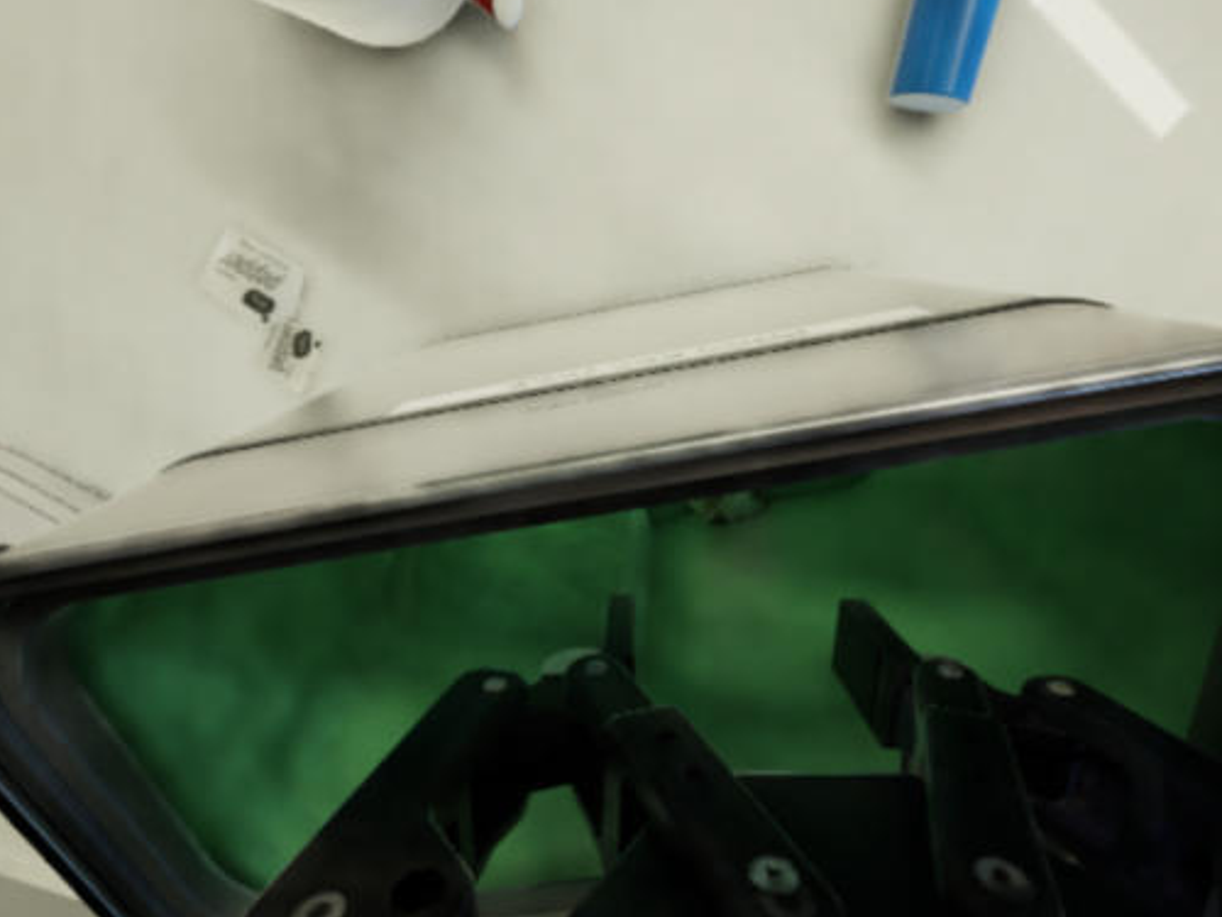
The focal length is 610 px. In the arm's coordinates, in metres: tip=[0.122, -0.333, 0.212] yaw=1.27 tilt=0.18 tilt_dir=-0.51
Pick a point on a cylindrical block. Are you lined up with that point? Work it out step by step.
Cylindrical block: pixel (951, 42)
Where the gripper would land: (699, 465)
Offset right in the image ~ 0.076 m
Offset up in the image ~ 0.160 m
Image right, in the arm's axes = (cos(yaw), sin(yaw)) = (cos(1.27), sin(1.27)) = (0.296, 0.955)
Image up, in the arm's axes = (-sin(yaw), cos(yaw)) = (-0.955, 0.296)
Move = offset right * image right + offset up * image up = 0.076 * (0.296, 0.955) + 0.160 * (-0.955, 0.296) = (-0.130, 0.120) m
Goal = tip + move = (0.122, -0.333) + (-0.130, 0.120) = (-0.008, -0.213) m
Length of the move = sqrt((-0.130)**2 + 0.120**2) = 0.177 m
Lined up (within 0.02 m)? 0.177 >= 0.02, so no
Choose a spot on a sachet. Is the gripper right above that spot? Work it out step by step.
Sachet: pixel (238, 270)
Where the gripper would land: (699, 465)
Offset right in the image ~ -0.208 m
Offset up in the image ~ 0.075 m
Image right, in the arm's axes = (cos(yaw), sin(yaw)) = (cos(1.27), sin(1.27)) = (0.296, 0.955)
Image up, in the arm's axes = (-sin(yaw), cos(yaw)) = (-0.955, 0.296)
Move = offset right * image right + offset up * image up = -0.208 * (0.296, 0.955) + 0.075 * (-0.955, 0.296) = (-0.133, -0.176) m
Goal = tip + move = (0.122, -0.333) + (-0.133, -0.176) = (-0.011, -0.509) m
Length of the move = sqrt((-0.133)**2 + (-0.176)**2) = 0.221 m
Lined up (within 0.02 m)? 0.221 >= 0.02, so no
